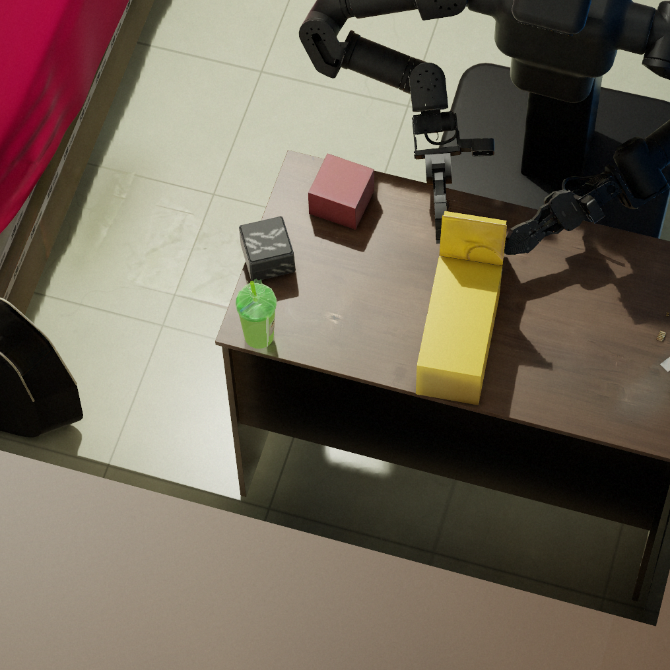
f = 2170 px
The depth at the spot at (567,420) is 4.49 metres.
From the lens, the yellow box at (459,303) is about 4.49 metres away.
The depth of the red box at (346,185) is 4.68 metres.
From the lens, the small black box at (259,253) is about 4.60 metres away.
Subtracting the depth of the green tumbler at (259,295) from that of the spot at (98,283) gives 1.13 metres.
The camera is separated from the spot at (210,146) by 5.77 metres.
In camera coordinates, the spot at (467,156) has a depth of 5.36 metres.
